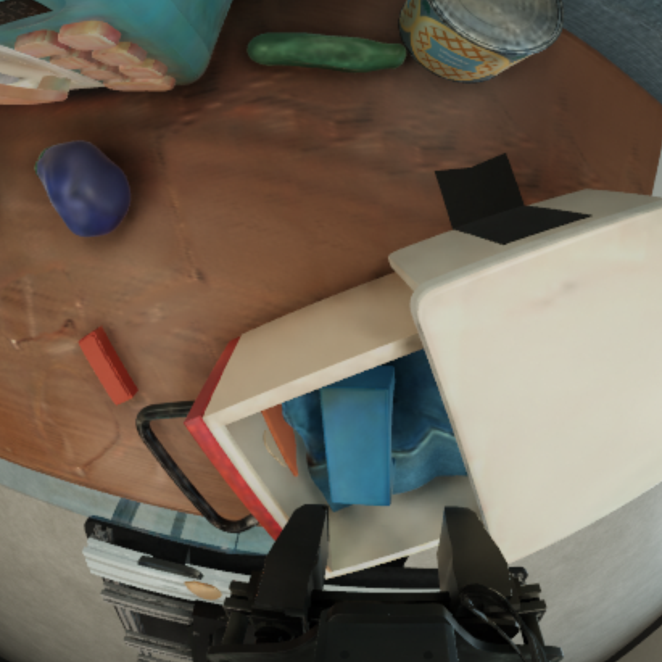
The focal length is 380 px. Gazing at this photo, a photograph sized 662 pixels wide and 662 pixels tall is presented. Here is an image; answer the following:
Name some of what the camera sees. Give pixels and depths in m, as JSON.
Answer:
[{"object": "purple toy eggplant", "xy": [82, 195], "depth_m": 0.146}, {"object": "green cucumber", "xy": [355, 53], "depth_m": 0.150}, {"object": "blue block", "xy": [371, 463], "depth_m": 0.155}, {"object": "white box", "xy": [543, 416], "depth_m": 0.118}, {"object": "red toy brick", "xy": [105, 371], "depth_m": 0.207}, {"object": "can", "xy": [511, 18], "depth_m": 0.113}]

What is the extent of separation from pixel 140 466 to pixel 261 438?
0.146 meters

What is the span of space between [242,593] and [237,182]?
0.182 meters

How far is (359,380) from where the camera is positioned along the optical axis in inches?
6.14

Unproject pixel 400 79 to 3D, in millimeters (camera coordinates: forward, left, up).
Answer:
(168, -30, 133)

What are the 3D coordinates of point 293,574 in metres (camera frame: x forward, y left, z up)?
(0.095, 0.013, -0.070)

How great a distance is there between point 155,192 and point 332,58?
11.2 cm

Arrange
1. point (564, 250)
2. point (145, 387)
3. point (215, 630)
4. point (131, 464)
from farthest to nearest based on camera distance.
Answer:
point (215, 630)
point (131, 464)
point (145, 387)
point (564, 250)

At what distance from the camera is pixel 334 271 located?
0.670ft

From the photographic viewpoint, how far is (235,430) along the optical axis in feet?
0.466

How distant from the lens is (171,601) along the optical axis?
1.042 ft

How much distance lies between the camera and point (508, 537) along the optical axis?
14.2cm

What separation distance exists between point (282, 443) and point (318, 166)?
5.52 inches

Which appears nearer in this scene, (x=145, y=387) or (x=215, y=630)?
(x=145, y=387)

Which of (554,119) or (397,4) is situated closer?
(397,4)

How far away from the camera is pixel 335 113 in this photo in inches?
6.90

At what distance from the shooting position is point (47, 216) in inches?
7.25

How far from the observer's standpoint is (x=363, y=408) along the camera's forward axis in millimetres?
150
